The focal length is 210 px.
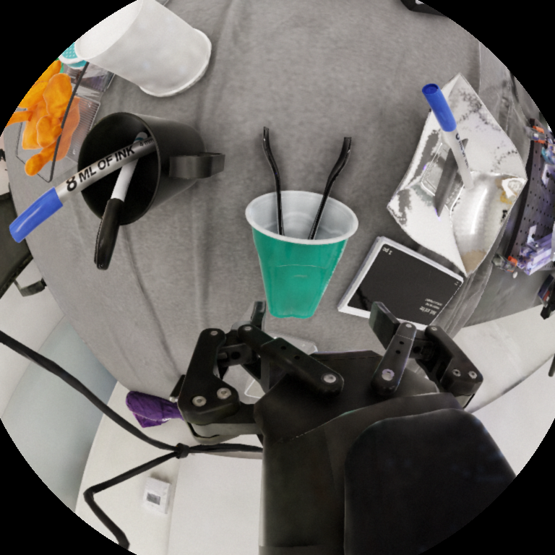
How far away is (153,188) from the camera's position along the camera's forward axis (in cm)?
17.9

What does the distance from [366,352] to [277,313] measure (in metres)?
0.142

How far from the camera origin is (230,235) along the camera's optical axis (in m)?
0.243

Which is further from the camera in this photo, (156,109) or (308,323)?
(308,323)

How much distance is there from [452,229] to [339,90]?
0.220 metres

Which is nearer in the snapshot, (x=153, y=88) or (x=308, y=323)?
(x=153, y=88)

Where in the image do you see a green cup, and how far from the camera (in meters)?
(298, 271), 0.174 meters

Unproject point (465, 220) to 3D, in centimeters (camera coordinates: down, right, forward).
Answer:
(-7.6, 25.1, 20.2)

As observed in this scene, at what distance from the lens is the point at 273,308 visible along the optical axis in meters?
0.229

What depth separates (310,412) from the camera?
0.214ft

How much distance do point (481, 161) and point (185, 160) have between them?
0.332 metres

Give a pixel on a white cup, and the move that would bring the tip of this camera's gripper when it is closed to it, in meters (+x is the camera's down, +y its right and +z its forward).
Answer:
(186,60), offset (-0.209, -0.112, -0.072)

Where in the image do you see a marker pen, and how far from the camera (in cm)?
(105, 165), 10.6 cm

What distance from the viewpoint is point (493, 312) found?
1.080ft

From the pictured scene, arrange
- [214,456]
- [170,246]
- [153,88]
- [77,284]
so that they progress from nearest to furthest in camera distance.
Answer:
[153,88]
[170,246]
[77,284]
[214,456]

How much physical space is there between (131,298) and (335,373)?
348mm

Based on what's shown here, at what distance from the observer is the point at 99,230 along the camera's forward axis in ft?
0.360

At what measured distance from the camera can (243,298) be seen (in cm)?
29.6

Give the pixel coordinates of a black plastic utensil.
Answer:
[342,157]

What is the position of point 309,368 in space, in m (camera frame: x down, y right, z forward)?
(0.037, 0.013, 0.080)

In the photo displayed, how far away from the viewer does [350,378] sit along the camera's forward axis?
0.082 meters
